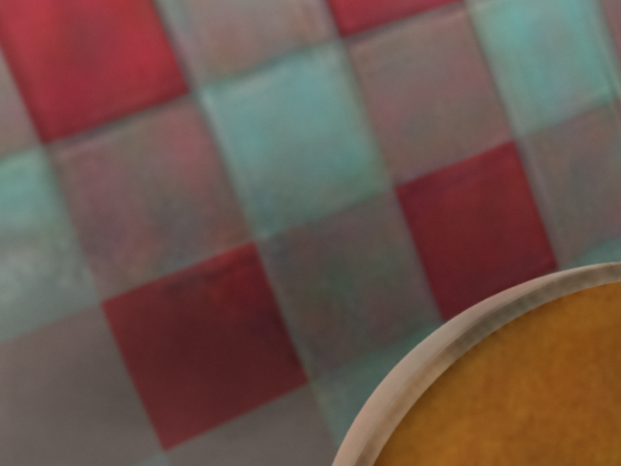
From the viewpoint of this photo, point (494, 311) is 132 millimetres away.
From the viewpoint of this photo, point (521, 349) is 143 millimetres away.
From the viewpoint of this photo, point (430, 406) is 140 millimetres away.
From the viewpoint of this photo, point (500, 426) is 143 millimetres away.
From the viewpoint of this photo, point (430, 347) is 136 millimetres away.
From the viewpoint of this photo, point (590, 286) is 135 millimetres away.
